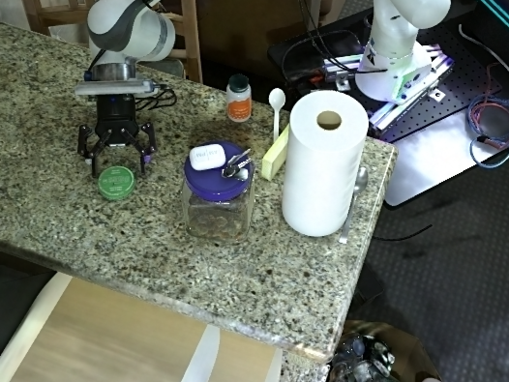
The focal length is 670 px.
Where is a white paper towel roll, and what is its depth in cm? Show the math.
Pixel: (325, 194)
Edges: (286, 154), (357, 171)
Span in pixels = sqrt((357 - 286)**2 + (171 - 154)**2) = 73 px
Physical span ~ 12.8 cm
Depth = focal length * physical span / span in pixels = 670 * 12.8 / 73 = 117.5 cm
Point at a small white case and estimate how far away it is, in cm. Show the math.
Pixel: (205, 160)
Edges: (189, 160), (224, 154)
Span in pixels = sqrt((224 - 189)**2 + (160 - 154)**2) = 36 px
Physical span ~ 6.0 cm
Depth = focal length * physical span / span in pixels = 670 * 6.0 / 36 = 111.7 cm
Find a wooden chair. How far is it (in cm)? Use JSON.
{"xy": [32, 6], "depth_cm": 186.3}
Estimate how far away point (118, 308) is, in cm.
127.8
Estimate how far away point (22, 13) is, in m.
2.021
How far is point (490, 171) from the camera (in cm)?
261.1
